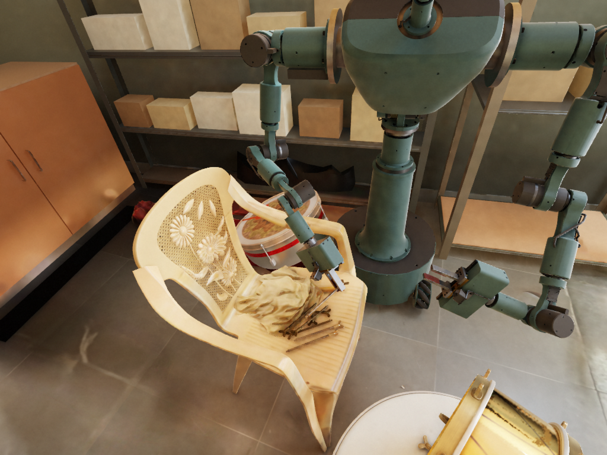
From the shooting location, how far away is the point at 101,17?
172.3 centimetres

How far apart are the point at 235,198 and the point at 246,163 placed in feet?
3.96

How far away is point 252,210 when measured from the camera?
1112 millimetres

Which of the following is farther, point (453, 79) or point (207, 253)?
point (207, 253)

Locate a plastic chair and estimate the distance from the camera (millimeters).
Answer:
(304, 370), 905 millimeters

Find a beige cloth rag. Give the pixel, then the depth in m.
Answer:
[274,298], 1.067 m

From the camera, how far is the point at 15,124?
157.8 centimetres

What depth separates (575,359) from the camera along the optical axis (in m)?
1.28

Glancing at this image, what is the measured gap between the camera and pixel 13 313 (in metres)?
1.60

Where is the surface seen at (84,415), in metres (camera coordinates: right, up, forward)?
(-0.844, -0.725, 1.221)

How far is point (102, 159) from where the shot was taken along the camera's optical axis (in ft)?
6.87

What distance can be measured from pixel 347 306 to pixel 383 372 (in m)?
0.43

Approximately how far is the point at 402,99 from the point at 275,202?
991 mm

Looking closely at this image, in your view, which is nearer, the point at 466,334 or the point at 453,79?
the point at 453,79

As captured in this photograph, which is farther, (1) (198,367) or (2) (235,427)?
(1) (198,367)

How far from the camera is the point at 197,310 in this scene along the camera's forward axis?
156.0cm

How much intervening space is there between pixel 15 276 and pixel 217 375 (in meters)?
1.26

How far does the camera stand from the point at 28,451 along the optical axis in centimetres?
114.1

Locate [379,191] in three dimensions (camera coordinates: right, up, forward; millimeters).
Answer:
(291, 139, 1210)
